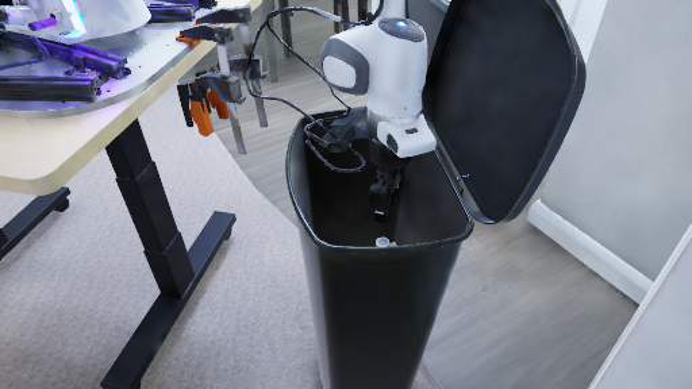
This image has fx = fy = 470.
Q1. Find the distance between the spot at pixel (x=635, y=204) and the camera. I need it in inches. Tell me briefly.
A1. Around 46.7 in.

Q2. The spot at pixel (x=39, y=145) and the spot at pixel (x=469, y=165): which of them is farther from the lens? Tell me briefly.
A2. Looks like the spot at pixel (x=469, y=165).

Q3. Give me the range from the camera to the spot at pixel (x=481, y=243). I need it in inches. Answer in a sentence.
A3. It's about 57.4 in away.

